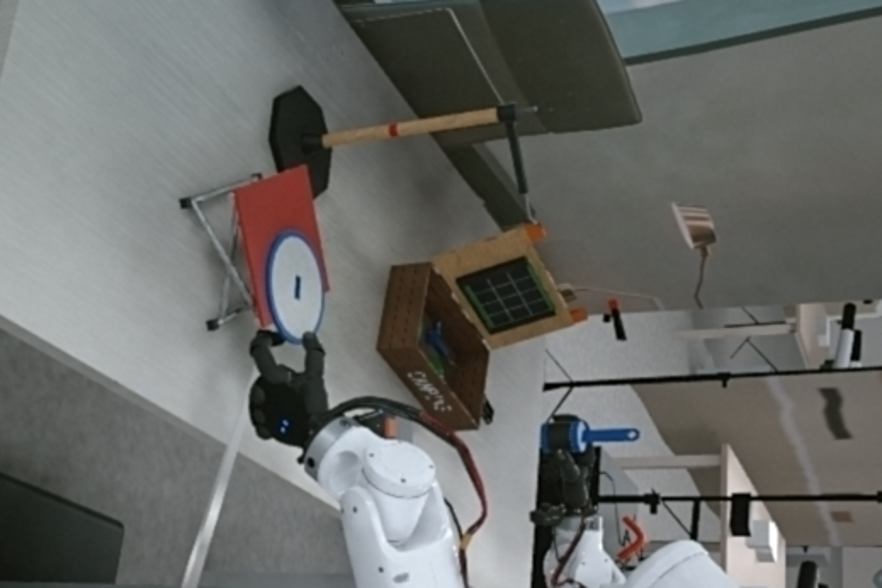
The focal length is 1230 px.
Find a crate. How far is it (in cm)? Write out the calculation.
Location: (412, 286)
Edge pixels: (398, 377), (541, 260)
Size in the image = √((541 - 398)² + (377 - 260)²) = 185 px
Actual size ≈ 28.8 cm
Distance = focal length × actual size / size in the image = 1230 × 28.8 / 185 = 191.5 cm
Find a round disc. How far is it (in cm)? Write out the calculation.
Location: (299, 265)
Edge pixels: (294, 231), (294, 344)
Size in the image = 344 - 231 = 113 px
Actual size ≈ 13.6 cm
Distance = focal length × actual size / size in the image = 1230 × 13.6 / 113 = 148.0 cm
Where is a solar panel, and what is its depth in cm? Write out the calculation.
Location: (517, 298)
Edge pixels: (480, 312), (542, 283)
Size in the image = √((542 - 480)² + (312 - 283)²) = 68 px
Actual size ≈ 11.5 cm
Distance = focal length × actual size / size in the image = 1230 × 11.5 / 68 = 208.0 cm
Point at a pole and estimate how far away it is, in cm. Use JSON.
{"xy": [310, 130], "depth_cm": 165.0}
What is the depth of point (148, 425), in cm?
255.7
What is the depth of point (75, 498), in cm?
233.5
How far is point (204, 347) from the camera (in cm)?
142.1
